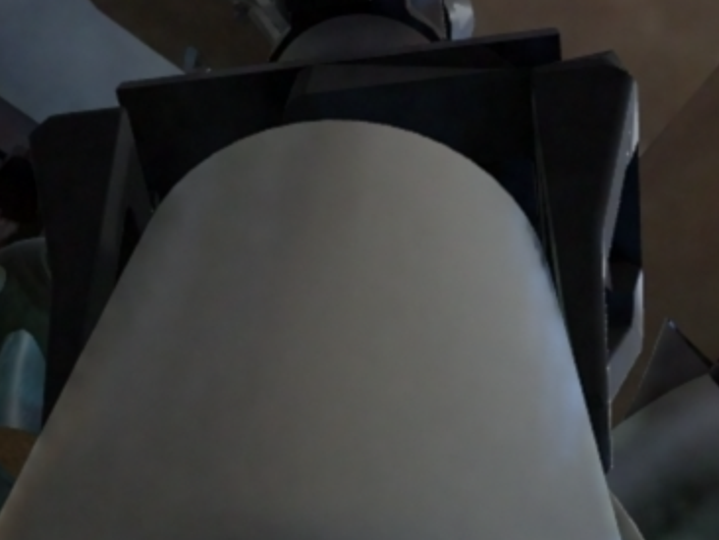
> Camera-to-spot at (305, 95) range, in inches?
7.5
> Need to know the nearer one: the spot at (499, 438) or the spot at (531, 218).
spot at (499, 438)
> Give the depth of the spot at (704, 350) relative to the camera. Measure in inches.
23.2
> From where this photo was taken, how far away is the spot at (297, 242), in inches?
4.6
